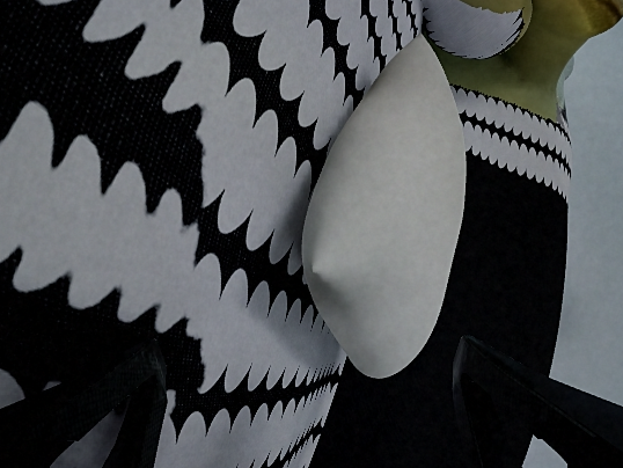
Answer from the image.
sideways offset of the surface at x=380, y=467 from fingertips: Right 78mm
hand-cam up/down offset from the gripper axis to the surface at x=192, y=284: Up 10mm
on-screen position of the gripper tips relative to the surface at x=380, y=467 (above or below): Above
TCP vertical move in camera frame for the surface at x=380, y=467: Down
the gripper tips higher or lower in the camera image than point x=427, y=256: Lower
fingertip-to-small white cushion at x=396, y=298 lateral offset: Right 39mm
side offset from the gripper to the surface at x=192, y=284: Left 42mm
